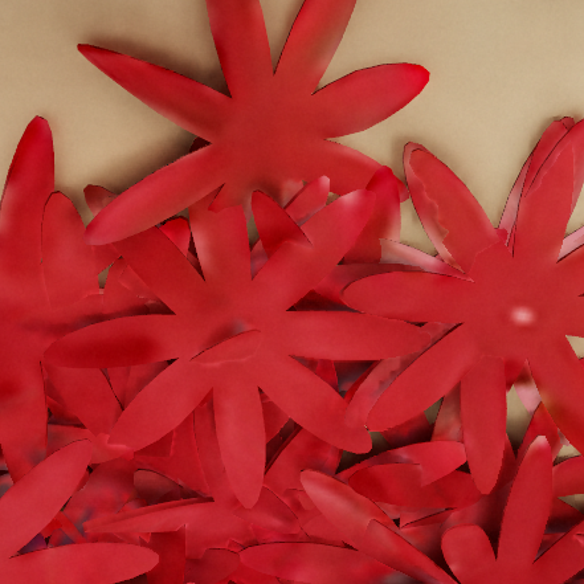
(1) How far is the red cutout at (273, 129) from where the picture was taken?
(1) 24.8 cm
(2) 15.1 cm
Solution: 2
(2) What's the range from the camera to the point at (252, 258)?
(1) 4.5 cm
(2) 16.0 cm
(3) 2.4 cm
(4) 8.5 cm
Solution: 2
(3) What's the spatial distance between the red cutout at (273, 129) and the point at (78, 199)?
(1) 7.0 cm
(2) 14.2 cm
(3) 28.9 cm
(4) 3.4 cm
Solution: 4
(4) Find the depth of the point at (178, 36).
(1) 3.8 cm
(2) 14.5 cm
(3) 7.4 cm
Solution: 2
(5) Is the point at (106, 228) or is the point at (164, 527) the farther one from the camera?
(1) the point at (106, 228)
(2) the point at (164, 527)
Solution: 2
